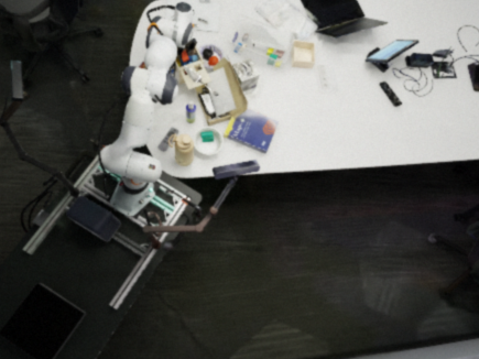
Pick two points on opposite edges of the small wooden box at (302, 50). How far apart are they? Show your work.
Actual span ≈ 15.8 cm
Endpoints: (302, 41), (302, 68)
Apparent span = 68 - 41 = 27 px
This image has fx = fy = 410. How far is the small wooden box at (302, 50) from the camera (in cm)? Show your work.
Distance from the camera = focal length * actual span / apparent span = 410 * 15.8 / 27 = 239.9 cm
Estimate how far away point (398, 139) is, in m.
2.308
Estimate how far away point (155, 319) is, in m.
2.610
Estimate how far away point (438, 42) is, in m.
2.530
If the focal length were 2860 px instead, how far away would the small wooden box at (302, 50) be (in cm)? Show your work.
Distance from the camera = focal length * actual span / apparent span = 2860 * 15.8 / 27 = 1673.6 cm
